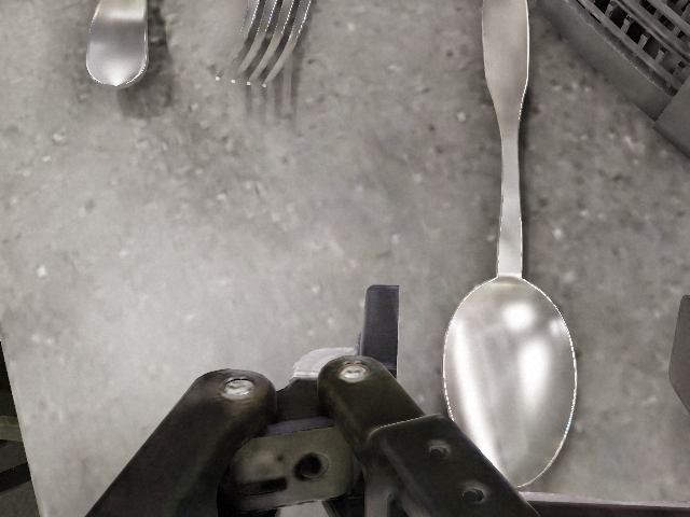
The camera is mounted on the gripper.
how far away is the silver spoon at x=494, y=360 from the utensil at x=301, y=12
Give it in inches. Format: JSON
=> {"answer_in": 5.4}
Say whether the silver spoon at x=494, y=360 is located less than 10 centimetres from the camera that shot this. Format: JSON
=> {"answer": false}
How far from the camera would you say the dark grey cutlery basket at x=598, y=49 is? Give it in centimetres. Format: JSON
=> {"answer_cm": 24.3}
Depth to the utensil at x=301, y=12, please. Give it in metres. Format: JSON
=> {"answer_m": 0.262}
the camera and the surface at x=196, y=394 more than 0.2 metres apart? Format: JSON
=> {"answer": false}
